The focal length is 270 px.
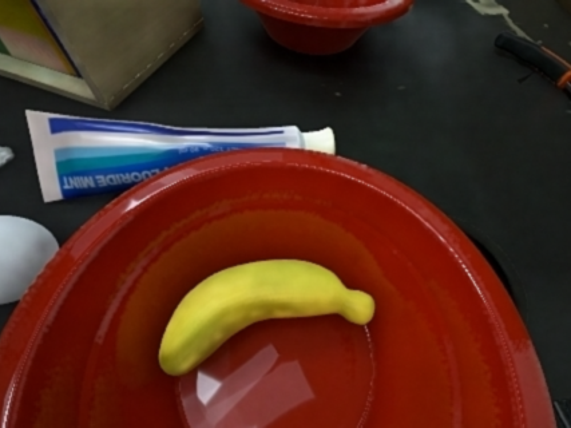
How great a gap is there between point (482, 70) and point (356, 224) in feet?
0.86

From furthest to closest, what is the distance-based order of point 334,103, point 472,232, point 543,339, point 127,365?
point 334,103 → point 472,232 → point 543,339 → point 127,365

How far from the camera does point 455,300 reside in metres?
0.11

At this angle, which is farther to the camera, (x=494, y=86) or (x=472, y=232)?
(x=494, y=86)

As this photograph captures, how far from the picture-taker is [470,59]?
0.28m

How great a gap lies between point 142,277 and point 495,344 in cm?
13.6

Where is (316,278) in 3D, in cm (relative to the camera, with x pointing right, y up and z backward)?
(1.4, -3.0, -12.5)

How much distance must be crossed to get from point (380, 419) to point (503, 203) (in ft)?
0.53

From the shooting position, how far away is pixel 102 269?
4.08 inches

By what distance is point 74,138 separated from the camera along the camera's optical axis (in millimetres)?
154

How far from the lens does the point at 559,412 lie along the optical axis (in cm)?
73.2

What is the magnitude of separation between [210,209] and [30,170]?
140mm

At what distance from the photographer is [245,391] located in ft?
0.40

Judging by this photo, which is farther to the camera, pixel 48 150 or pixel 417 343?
pixel 48 150

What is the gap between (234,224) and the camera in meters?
0.14

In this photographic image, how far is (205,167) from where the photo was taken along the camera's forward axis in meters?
0.12

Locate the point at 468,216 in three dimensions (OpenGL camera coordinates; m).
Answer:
(0.123, -0.001, -0.180)
